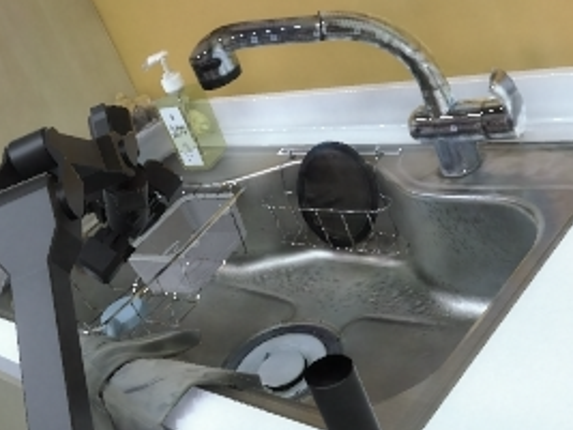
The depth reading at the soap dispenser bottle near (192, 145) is 1293 mm.
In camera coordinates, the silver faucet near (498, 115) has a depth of 917 mm.
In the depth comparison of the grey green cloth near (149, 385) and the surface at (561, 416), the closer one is the surface at (561, 416).
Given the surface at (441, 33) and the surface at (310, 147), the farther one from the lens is the surface at (310, 147).
